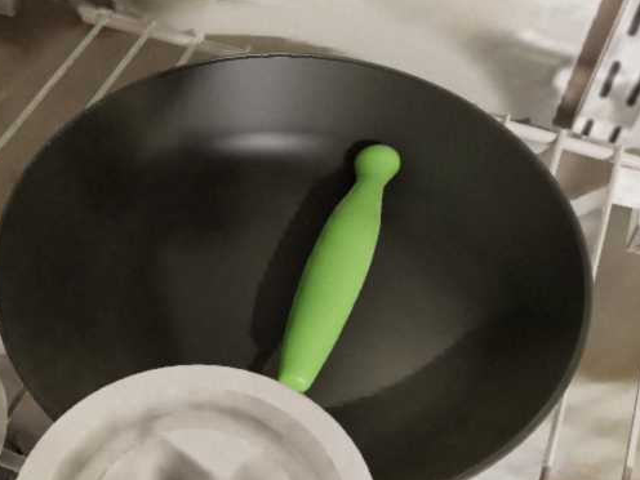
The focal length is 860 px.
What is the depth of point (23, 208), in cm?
30.5
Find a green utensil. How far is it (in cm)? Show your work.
Pixel: (350, 223)
Endpoints: (310, 255), (365, 278)
Size in the image = √((365 − 310)² + (278 − 255)²) = 60 px
Real size ≈ 2.2 cm
Distance = focal length × real size / size in the image = 860 × 2.2 / 60 = 31.5 cm
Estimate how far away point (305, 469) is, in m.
0.106
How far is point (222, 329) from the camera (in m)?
0.316
